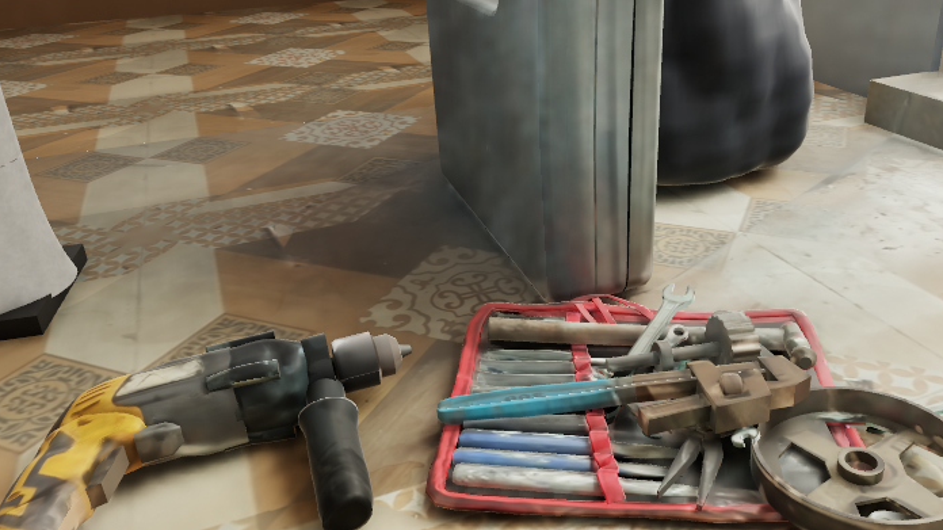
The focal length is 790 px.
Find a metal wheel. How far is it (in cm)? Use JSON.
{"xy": [823, 410], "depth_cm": 61.6}
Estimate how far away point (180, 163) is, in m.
1.24
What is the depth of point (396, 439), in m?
0.62
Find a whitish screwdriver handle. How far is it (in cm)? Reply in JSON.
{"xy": [573, 484], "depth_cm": 54.8}
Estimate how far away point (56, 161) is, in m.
1.26
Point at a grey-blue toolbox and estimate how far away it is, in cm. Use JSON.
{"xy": [515, 148], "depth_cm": 78.7}
